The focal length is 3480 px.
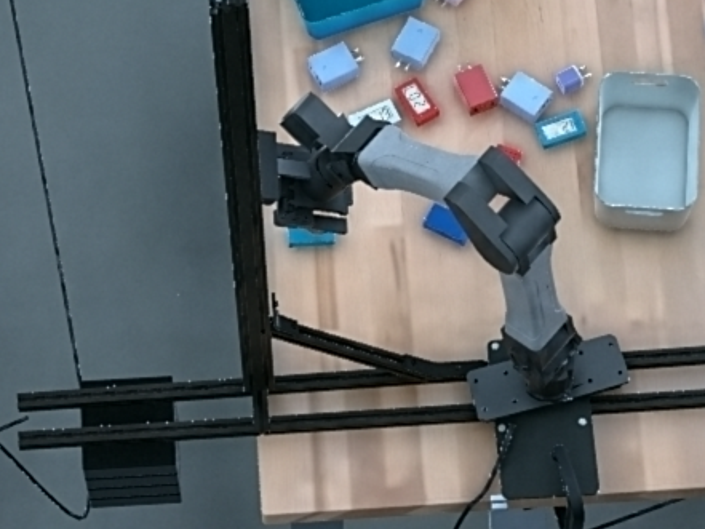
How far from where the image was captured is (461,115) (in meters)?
4.62

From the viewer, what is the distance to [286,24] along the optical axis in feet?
15.34

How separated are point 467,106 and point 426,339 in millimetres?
332

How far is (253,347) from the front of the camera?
14.139ft

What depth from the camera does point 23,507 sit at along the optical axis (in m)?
5.30

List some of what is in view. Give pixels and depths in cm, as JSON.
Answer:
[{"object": "grey bin", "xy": [661, 115], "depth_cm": 461.5}, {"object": "light blue charger", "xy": [341, 63], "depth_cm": 461.8}]

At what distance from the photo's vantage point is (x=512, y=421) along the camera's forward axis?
4.42 meters

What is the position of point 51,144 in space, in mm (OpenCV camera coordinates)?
(-478, -190, 5537)

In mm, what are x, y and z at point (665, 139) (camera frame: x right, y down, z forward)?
(414, -165, 4601)

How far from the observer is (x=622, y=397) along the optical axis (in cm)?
443.9

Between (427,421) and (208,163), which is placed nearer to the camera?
(427,421)

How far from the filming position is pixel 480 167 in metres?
4.09

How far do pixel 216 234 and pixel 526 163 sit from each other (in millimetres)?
994

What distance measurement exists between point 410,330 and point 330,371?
4.65 inches

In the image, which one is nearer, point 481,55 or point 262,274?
point 262,274

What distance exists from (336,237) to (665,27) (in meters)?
0.54

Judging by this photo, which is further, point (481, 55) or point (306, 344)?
point (481, 55)

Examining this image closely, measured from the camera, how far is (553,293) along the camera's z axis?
423.0cm
